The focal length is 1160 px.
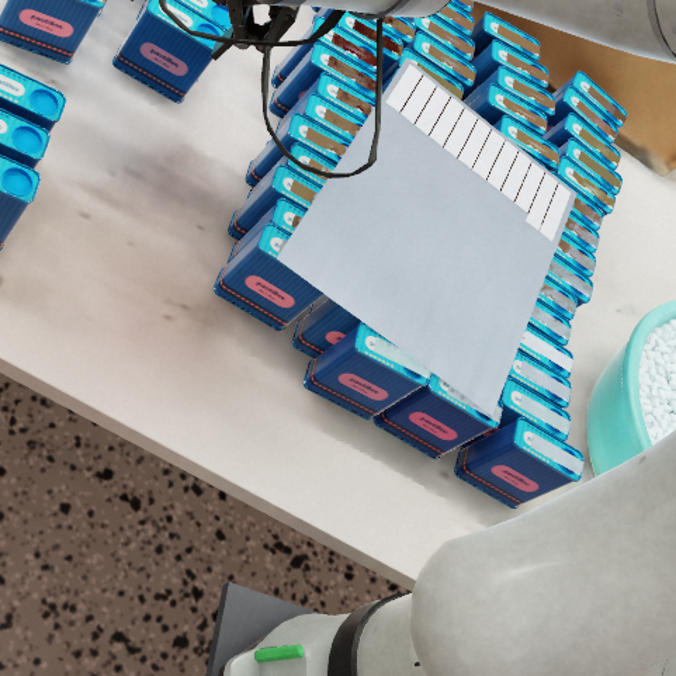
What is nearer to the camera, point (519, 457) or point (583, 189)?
point (519, 457)

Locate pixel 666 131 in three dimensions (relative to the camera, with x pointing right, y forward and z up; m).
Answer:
(0.421, 1.505, 0.265)

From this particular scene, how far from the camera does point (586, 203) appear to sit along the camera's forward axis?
131.4 cm

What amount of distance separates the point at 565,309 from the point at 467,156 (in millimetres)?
191

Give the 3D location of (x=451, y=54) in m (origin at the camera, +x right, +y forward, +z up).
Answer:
(0.127, 1.300, 0.318)

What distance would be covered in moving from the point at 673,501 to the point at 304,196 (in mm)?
568

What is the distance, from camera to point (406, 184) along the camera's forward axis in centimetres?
117.1

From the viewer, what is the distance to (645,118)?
4.915 ft

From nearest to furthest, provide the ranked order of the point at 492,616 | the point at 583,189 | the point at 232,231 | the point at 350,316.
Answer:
the point at 492,616
the point at 350,316
the point at 232,231
the point at 583,189

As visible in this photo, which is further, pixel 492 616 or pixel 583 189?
pixel 583 189

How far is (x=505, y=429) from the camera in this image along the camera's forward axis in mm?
1132

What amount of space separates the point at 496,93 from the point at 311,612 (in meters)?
0.62

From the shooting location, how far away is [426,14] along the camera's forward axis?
831 millimetres

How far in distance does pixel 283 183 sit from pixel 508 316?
0.27 metres

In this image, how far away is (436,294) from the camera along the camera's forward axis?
112.9cm

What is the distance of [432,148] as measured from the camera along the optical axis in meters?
1.21

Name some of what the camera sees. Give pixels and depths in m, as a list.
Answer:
- grey label sheet (482,235): 1.197 m
- candy tin (56,13): 1.065 m

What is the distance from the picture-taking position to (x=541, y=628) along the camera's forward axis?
0.63 m
